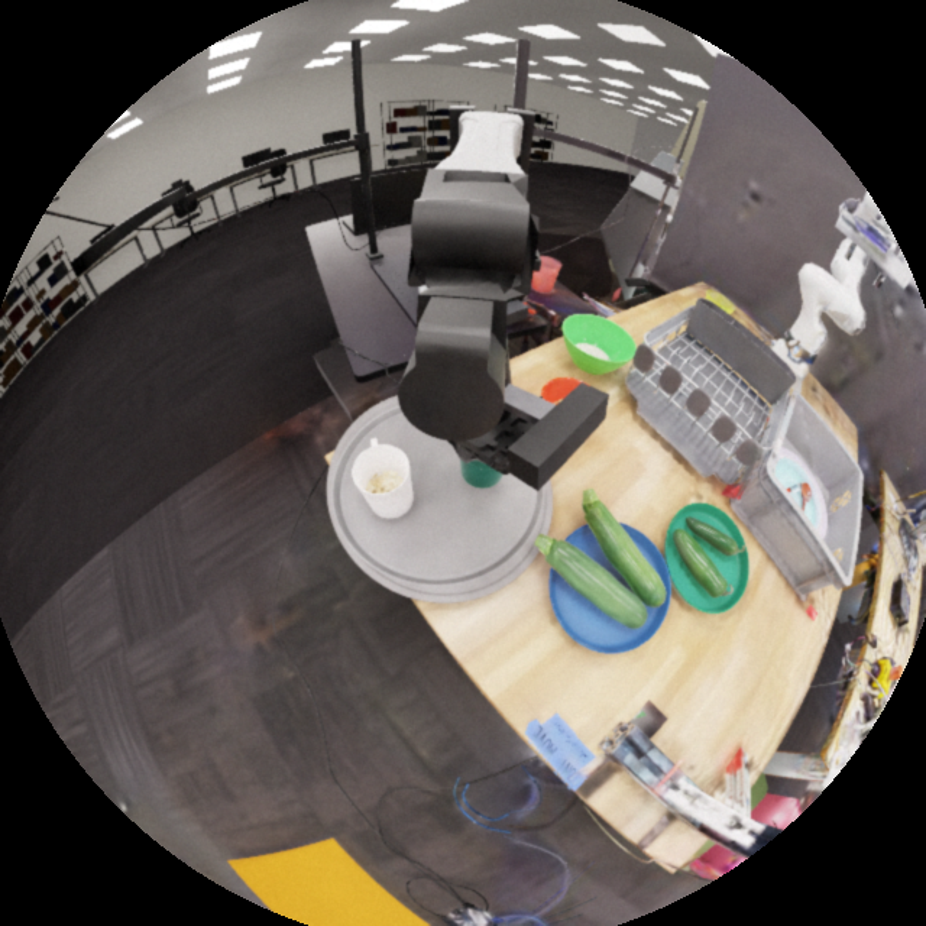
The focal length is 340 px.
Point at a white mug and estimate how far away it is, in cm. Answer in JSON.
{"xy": [404, 494], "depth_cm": 41.8}
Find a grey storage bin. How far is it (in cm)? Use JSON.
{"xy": [837, 475], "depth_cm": 45.7}
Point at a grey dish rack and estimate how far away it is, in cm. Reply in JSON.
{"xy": [705, 408], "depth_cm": 44.4}
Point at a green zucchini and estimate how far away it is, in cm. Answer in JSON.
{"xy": [602, 589], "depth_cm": 36.5}
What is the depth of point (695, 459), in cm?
50.6
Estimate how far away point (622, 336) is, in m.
0.623
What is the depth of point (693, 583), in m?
0.405
